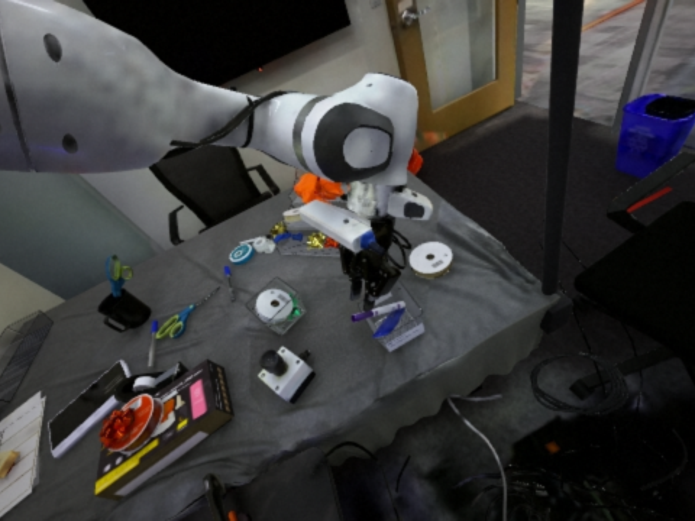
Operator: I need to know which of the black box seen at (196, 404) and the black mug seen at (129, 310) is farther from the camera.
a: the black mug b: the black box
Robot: a
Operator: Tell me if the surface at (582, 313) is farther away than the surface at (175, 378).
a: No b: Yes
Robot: b
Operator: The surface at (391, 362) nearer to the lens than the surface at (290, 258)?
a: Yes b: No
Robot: a
